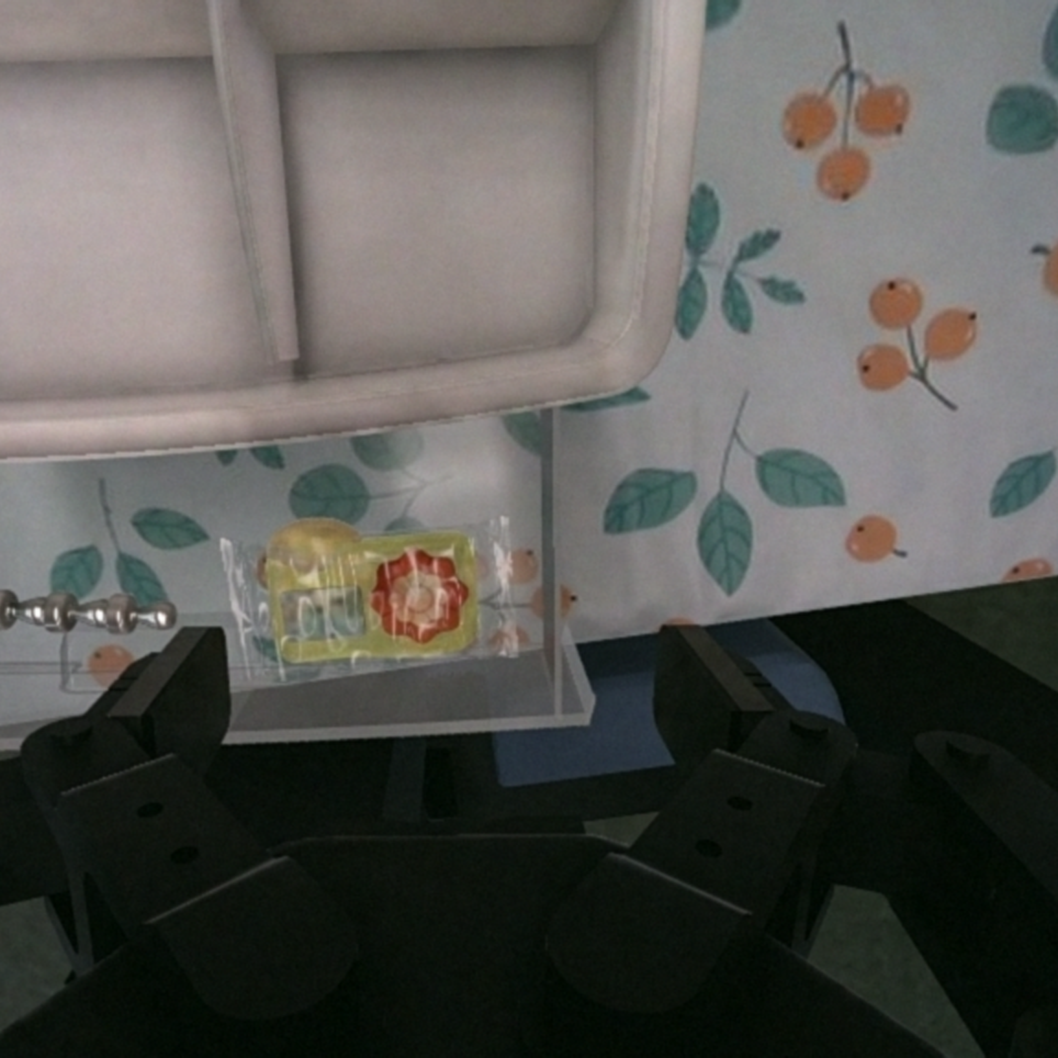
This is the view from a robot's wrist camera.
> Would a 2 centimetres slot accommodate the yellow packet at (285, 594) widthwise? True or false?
false
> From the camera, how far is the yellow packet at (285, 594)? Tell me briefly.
The camera is 18.6 centimetres from the yellow packet at (285, 594).
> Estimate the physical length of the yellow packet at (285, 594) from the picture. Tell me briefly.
Probably 7.3 centimetres.
